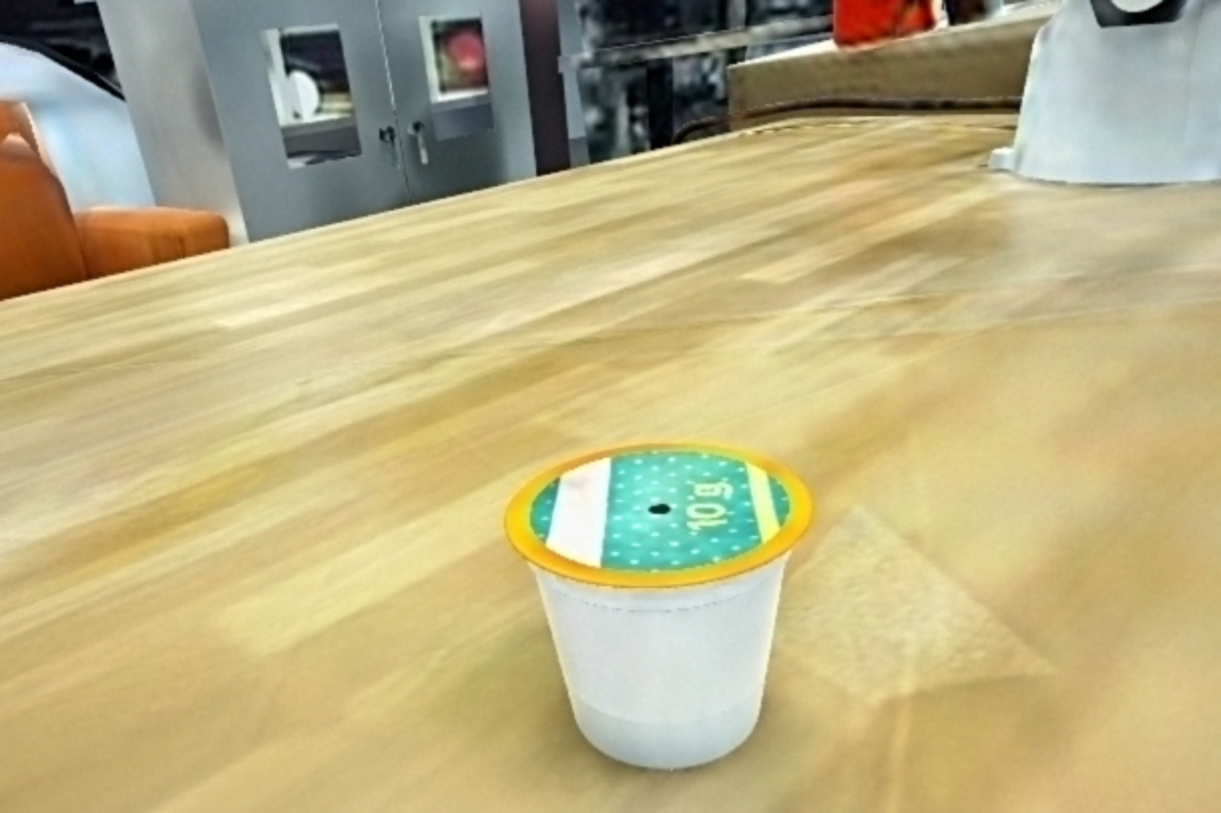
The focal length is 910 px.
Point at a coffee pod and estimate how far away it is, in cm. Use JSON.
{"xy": [675, 669], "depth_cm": 14.4}
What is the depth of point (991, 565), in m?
0.204
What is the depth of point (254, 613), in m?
0.218
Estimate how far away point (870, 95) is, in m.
1.059
